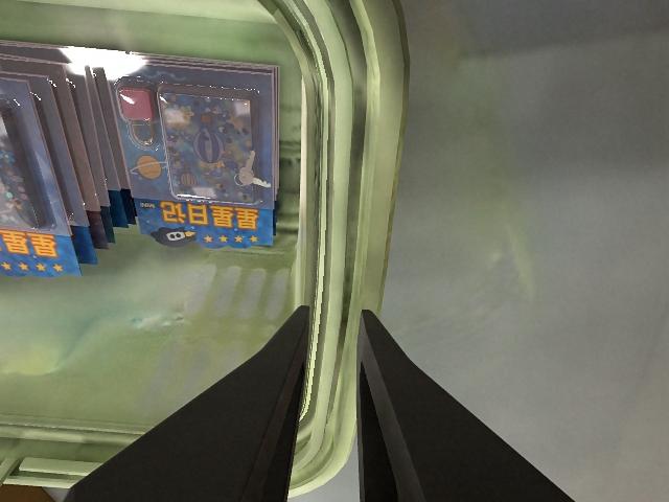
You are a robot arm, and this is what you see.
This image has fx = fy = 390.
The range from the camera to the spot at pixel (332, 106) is 10.9 cm.
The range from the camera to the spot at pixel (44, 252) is 24.0 cm.
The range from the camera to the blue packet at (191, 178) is 25.0 cm.
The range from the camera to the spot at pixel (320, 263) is 13.9 cm.
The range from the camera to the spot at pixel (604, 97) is 26.4 cm.
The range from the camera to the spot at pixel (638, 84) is 25.9 cm.
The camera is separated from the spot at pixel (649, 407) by 42.0 cm.
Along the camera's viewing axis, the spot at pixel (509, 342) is 38.0 cm out.
